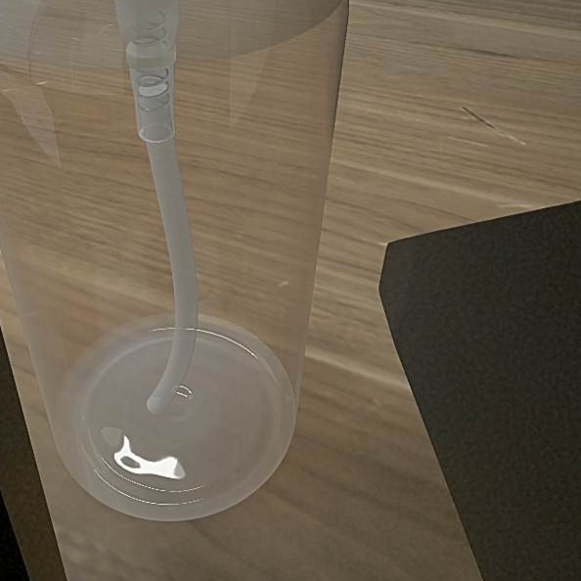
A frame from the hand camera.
Along the gripper's pointing direction, point (x=379, y=473) lies ahead of the fingertips by 1.2 cm.
The left/right gap between the gripper fingers and point (x=434, y=2) measures 14.9 cm right.
Point (x=434, y=2) lies at roughly 43.0 cm from the camera.
Point (x=575, y=0) lies roughly 41.7 cm from the fingertips.
